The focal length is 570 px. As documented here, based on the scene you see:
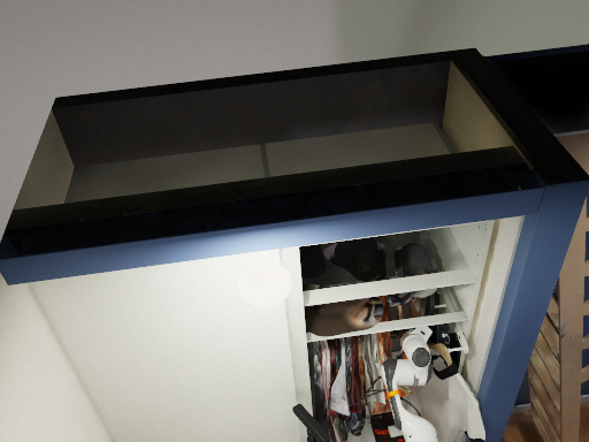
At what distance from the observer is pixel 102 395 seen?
1993 millimetres

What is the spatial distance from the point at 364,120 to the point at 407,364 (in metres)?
0.933

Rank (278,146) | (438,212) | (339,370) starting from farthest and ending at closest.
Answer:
(339,370)
(278,146)
(438,212)

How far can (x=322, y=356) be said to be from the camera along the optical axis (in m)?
2.351

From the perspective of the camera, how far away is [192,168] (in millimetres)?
2106

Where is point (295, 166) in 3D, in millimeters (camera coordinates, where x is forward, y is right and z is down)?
(2076, 2, -198)

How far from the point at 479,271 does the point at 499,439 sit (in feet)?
2.926

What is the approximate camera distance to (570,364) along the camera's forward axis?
2.564m

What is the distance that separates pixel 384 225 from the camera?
1.518 m

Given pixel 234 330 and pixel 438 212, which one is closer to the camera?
pixel 438 212

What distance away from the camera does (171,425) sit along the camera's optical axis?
7.122 ft

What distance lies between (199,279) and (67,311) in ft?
1.337

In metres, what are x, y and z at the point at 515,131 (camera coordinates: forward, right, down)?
(1.697, 0.656, -0.264)

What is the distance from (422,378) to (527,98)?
104.7 cm

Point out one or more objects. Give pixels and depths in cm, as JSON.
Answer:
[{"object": "white shirt", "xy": [338, 390], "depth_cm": 234.0}, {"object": "white rack", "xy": [458, 330], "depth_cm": 219.2}]

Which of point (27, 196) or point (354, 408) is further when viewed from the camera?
point (354, 408)

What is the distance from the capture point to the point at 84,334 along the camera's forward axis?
5.830 feet

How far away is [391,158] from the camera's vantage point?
2075 millimetres
